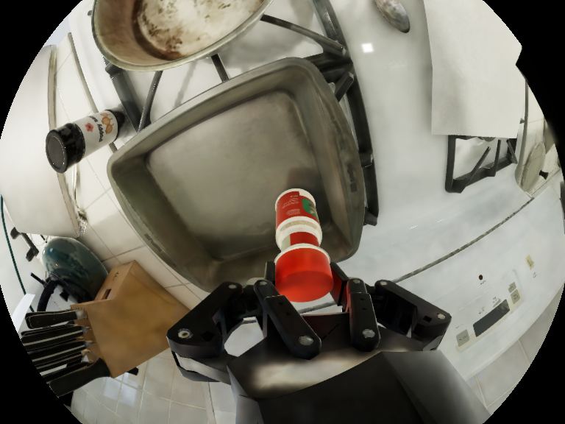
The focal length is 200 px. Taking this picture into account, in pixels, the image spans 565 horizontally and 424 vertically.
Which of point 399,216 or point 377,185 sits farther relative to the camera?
point 399,216

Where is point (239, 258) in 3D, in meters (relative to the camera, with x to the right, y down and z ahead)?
(-0.061, 0.065, 0.274)

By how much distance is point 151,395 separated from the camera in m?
0.257

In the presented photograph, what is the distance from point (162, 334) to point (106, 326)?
12.7 cm

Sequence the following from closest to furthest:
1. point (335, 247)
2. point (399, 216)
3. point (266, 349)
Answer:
point (266, 349), point (335, 247), point (399, 216)

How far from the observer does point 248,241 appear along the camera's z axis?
0.861 ft

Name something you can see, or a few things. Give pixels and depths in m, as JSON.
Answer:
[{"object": "black lid spice bottle", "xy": [115, 121], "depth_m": 0.158}, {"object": "stove grate", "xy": [459, 182], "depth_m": 0.246}, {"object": "red lid spice bottle", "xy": [293, 213], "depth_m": 0.182}]

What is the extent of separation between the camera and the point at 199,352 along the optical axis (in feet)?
0.198

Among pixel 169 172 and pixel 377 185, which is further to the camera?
pixel 377 185

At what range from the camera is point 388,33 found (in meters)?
0.143

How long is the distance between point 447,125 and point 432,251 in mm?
205

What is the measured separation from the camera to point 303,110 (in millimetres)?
166

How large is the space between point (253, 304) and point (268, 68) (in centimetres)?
15.5

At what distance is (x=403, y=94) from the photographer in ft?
0.615

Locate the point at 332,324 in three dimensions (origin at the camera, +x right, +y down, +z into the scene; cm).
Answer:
(2.3, 5.3, 8.2)

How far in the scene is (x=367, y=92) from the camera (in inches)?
7.44

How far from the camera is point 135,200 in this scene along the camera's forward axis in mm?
174

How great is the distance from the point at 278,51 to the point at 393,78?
140mm
